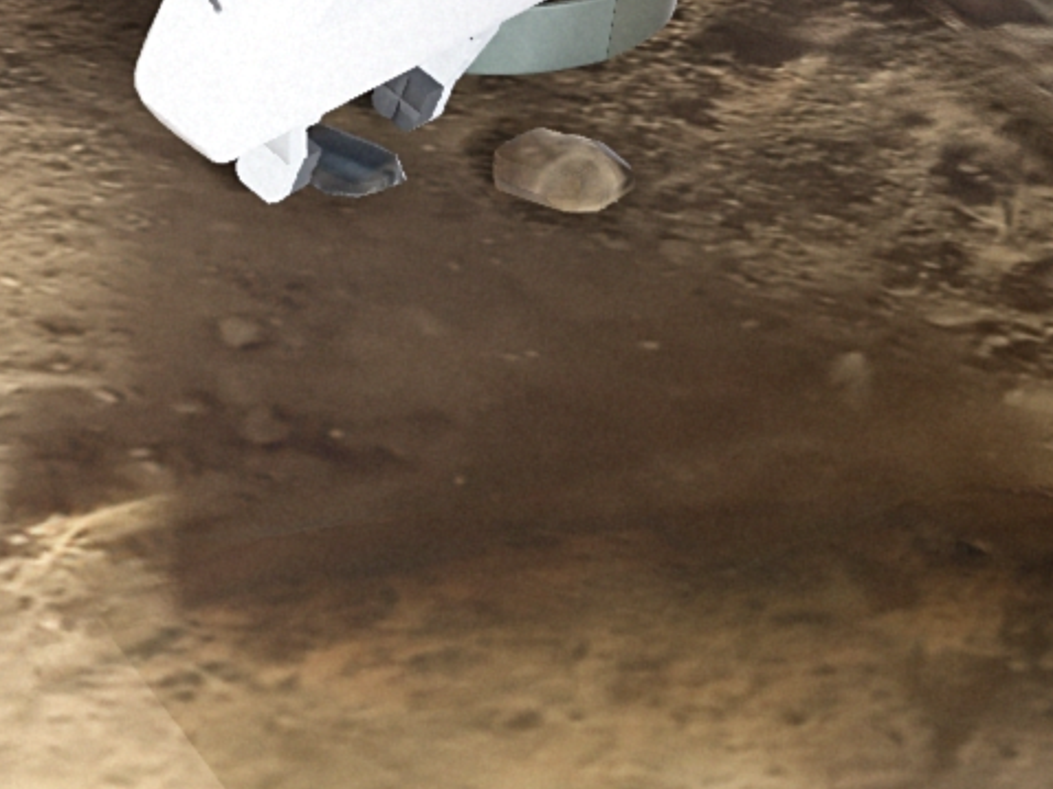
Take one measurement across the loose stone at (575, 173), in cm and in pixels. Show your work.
Physical size ≈ 4.6 cm
Endpoints: (494, 156), (634, 187)
Apparent size = √((634 - 494)² + (187 - 156)²) = 143 px
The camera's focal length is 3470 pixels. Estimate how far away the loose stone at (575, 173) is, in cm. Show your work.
Distance = focal length · physical size / apparent size = 3470 · 4.6 / 143 = 111.6 cm
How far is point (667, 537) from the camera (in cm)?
91.0
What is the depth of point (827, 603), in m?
0.890
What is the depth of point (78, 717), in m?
0.828
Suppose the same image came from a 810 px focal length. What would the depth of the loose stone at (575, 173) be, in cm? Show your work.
Distance = focal length · physical size / apparent size = 810 · 4.6 / 143 = 26.1 cm
